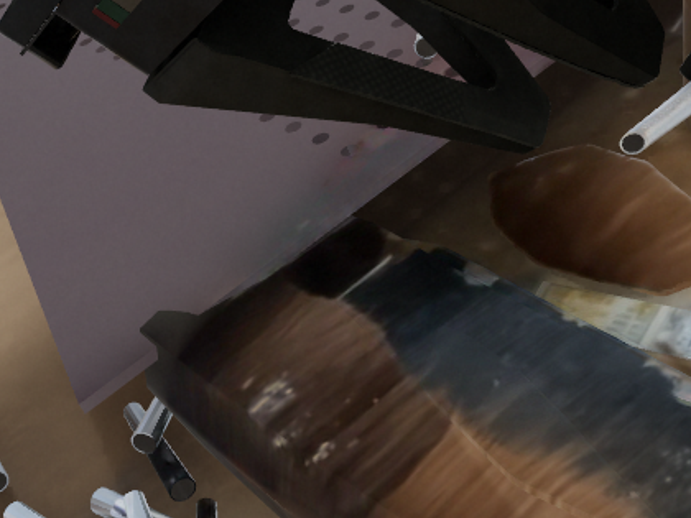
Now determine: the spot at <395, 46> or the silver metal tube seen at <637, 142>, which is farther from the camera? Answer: spot at <395, 46>
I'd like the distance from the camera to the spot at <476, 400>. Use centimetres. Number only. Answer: 29.0
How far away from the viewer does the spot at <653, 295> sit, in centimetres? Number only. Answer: 34.8
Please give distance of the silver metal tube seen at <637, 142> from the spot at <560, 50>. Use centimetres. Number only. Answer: 4.5
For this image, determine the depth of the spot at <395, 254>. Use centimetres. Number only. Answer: 34.1
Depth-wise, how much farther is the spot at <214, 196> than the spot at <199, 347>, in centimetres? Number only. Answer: 5.6
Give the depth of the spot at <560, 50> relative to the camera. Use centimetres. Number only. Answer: 20.3
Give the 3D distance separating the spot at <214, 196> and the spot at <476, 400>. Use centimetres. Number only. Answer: 12.3
